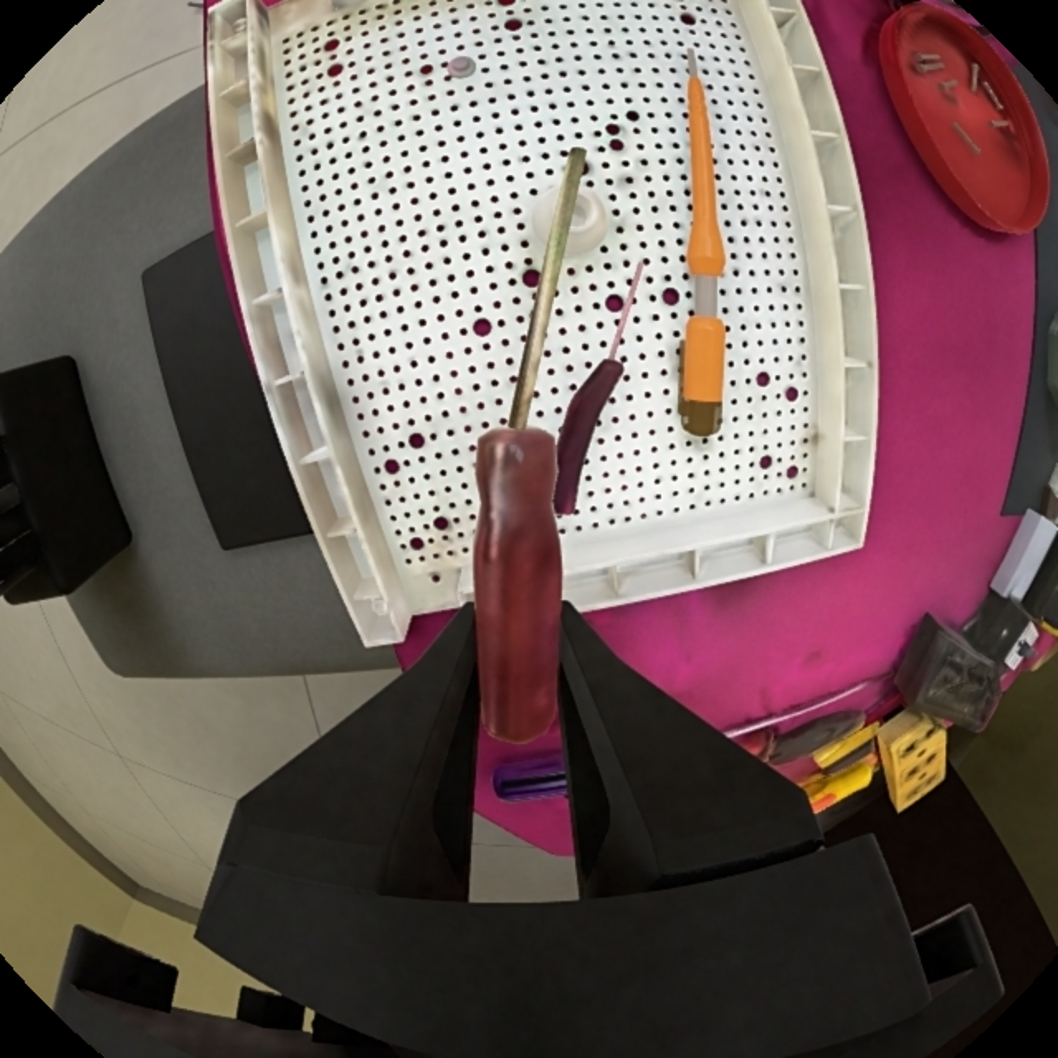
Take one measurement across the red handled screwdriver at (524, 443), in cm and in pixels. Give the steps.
Physical size ≈ 1.5 cm
Endpoints: (476, 441), (555, 445)
Size in the image = √((555 - 476)² + (445 - 441)²) = 79 px
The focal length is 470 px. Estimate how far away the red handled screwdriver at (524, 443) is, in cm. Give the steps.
Depth = focal length × physical size / size in the image = 470 × 1.5 / 79 = 8.9 cm
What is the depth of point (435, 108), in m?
0.092
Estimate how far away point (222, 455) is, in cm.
24.3
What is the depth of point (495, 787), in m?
0.194
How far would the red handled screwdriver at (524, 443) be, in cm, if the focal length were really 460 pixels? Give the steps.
Depth = focal length × physical size / size in the image = 460 × 1.5 / 79 = 8.7 cm
